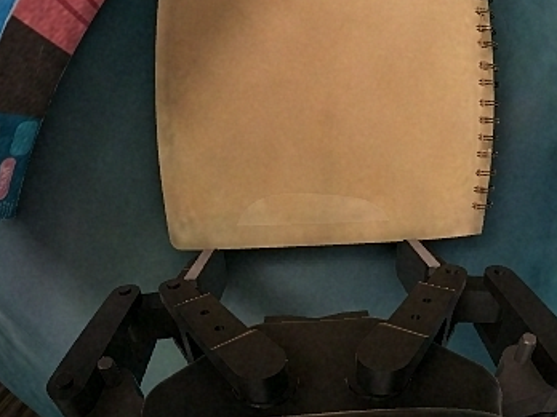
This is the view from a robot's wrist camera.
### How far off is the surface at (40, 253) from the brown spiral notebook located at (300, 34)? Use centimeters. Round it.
20 cm

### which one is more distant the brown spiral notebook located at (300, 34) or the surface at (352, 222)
the surface at (352, 222)

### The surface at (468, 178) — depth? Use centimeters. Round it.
12 cm

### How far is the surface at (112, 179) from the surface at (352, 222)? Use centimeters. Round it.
12 cm

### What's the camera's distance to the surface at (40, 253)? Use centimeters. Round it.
17 cm

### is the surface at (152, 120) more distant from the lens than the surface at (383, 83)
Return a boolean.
true

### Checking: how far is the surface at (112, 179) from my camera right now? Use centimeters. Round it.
15 cm

